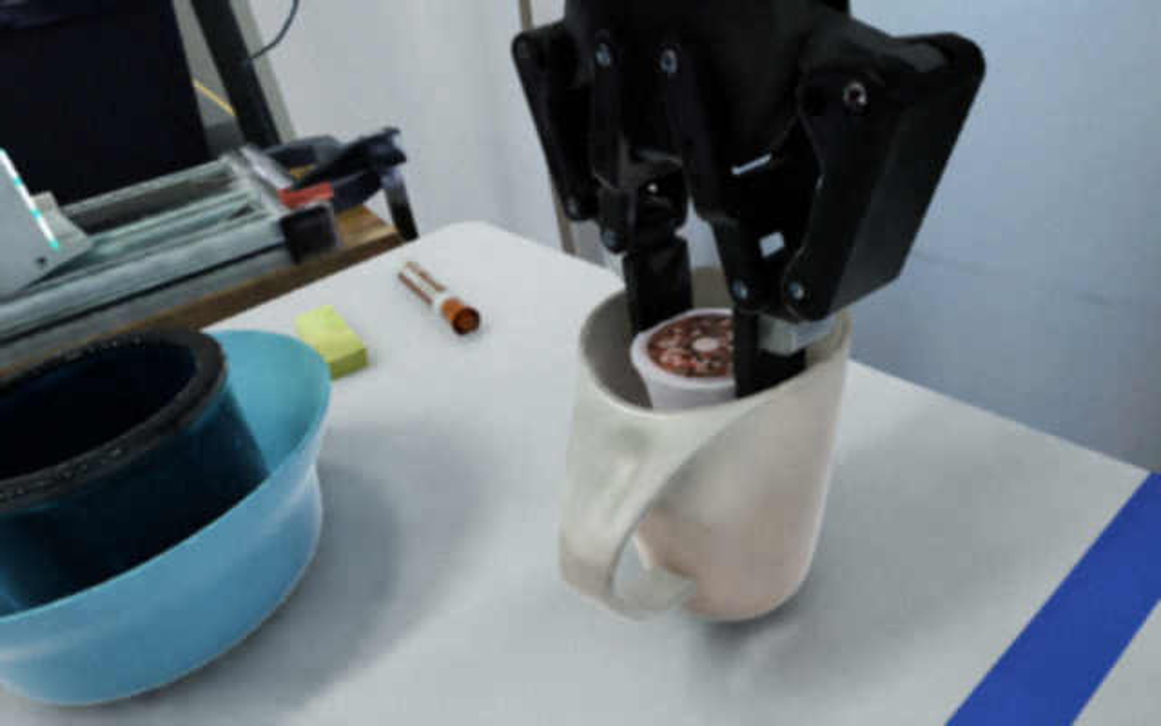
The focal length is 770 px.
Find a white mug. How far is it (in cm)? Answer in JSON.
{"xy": [744, 481], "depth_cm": 21.7}
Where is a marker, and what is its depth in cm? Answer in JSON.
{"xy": [429, 284], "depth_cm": 50.2}
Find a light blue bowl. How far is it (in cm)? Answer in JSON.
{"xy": [75, 661], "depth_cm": 25.8}
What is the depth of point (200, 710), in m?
0.270
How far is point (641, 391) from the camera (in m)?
0.277
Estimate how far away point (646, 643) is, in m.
0.264
